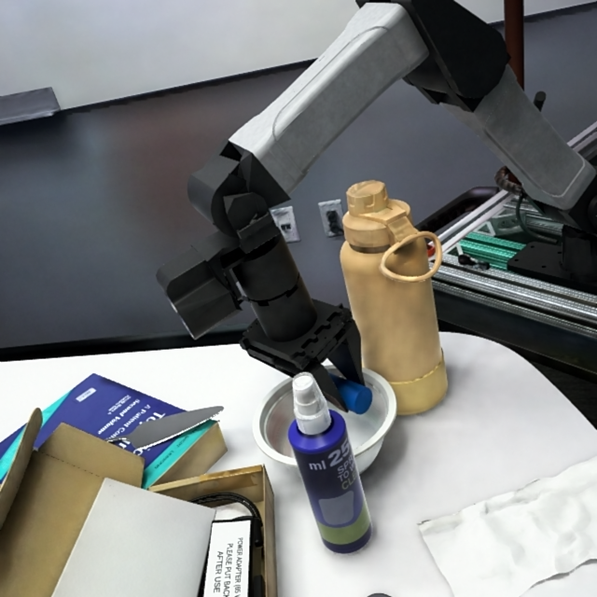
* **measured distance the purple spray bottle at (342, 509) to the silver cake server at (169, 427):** 10 in
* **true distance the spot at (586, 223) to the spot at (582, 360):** 6 in
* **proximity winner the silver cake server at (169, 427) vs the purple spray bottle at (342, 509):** the purple spray bottle
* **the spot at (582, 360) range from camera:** 30 in
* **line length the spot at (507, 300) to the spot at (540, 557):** 15 in
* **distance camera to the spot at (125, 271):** 89 in
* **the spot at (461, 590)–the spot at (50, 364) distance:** 28 in
